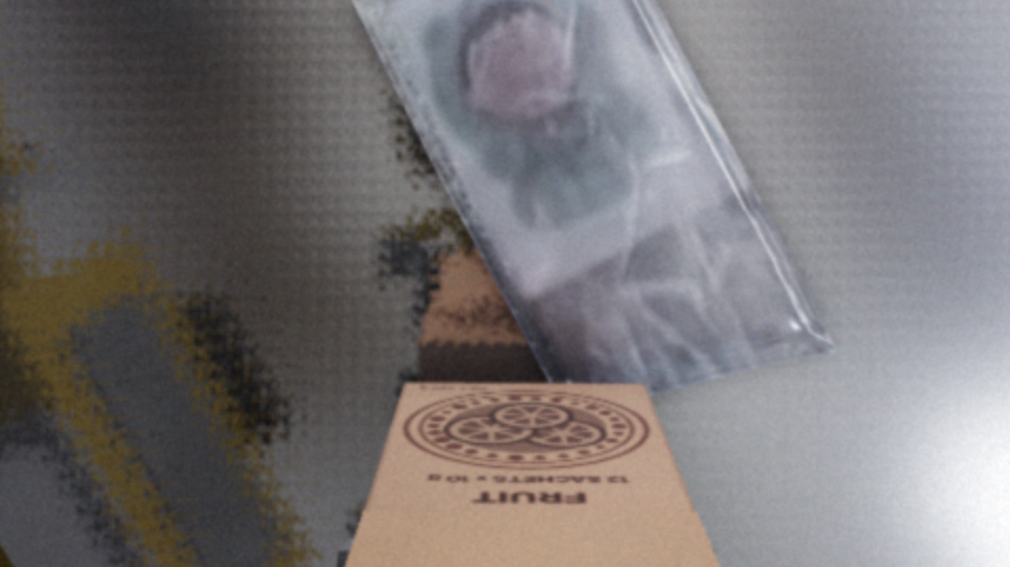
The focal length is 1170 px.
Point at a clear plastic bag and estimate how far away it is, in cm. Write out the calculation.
Location: (530, 140)
Endpoints: (470, 234), (712, 108)
Apparent span = sqrt((712 - 470)^2 + (234 - 108)^2) = 273 px
True span: about 8.4 cm
Distance = focal length * true span / apparent span = 1170 * 8.4 / 273 = 36.0 cm
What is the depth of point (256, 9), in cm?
35.5
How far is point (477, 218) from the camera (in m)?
0.364
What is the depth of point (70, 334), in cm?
37.7
